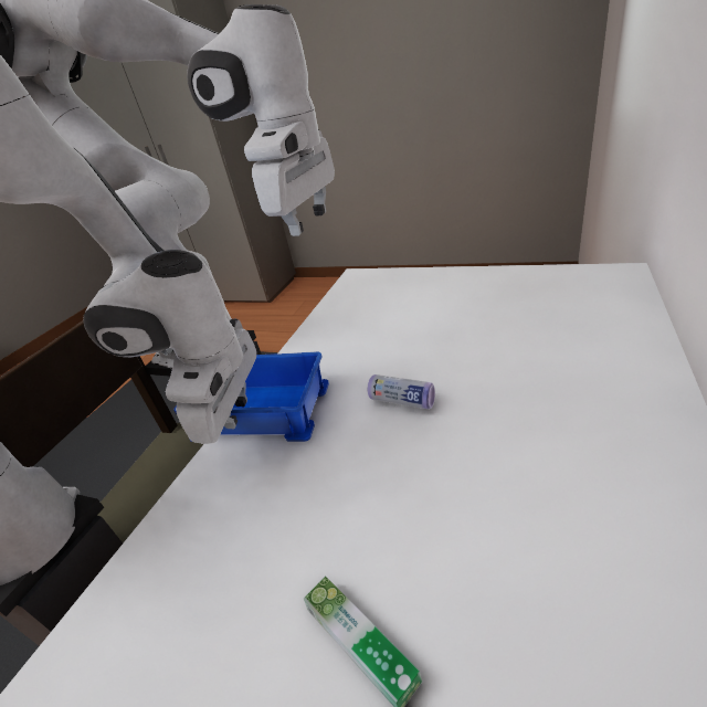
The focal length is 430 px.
Estimate the distance between the camera and the spot at pixel [19, 415].
(1) 29.0 inches (2) 57.2 inches
=> (1)
Quick one: the long box at [381, 664] or the purple cylinder at [399, 386], which is farther out from the camera?
(1) the purple cylinder (2) the long box
=> (1)
Determine the distance from the purple cylinder at [399, 386] to the spot at pixel [528, 294].
(1) 36.4 inches (2) 18.5 inches (3) 25.9 inches
=> (2)
From the camera, how far is the spot at pixel [316, 475]?
(1) 51.3 inches (2) 99.6 inches (3) 26.4 inches
=> (3)
I need to know which is nearer the camera, the spot at pixel [12, 34] or the spot at pixel [688, 0].
(1) the spot at pixel [688, 0] (2) the spot at pixel [12, 34]
=> (2)
